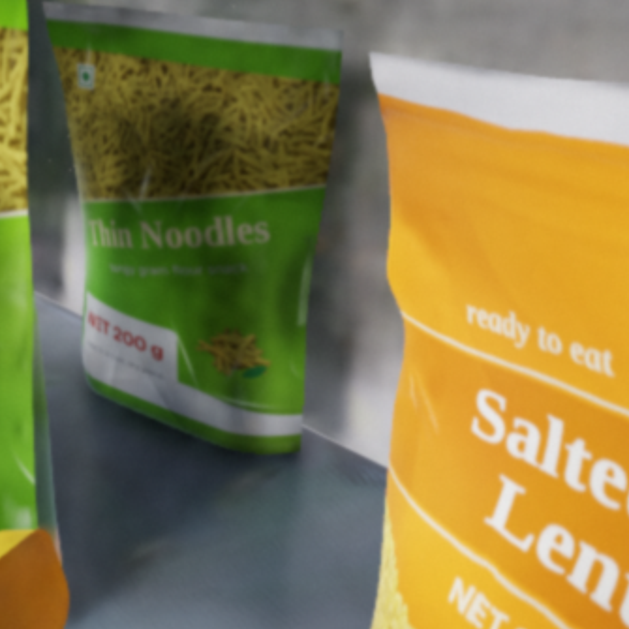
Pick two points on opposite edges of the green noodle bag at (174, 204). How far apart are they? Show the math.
Real size ≈ 25.0 cm
Opposite edges: (153, 418), (194, 17)
Size in pixels = √((194 - 153)² + (418 - 17)²) = 403 px
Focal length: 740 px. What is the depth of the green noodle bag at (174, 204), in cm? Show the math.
Distance from the camera = focal length · real size / size in pixels = 740 · 25.0 / 403 = 45.9 cm
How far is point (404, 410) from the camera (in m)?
0.224
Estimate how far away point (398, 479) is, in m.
0.223
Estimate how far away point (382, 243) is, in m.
0.489
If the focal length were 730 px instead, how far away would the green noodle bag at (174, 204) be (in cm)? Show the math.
Distance from the camera = focal length · real size / size in pixels = 730 · 25.0 / 403 = 45.3 cm
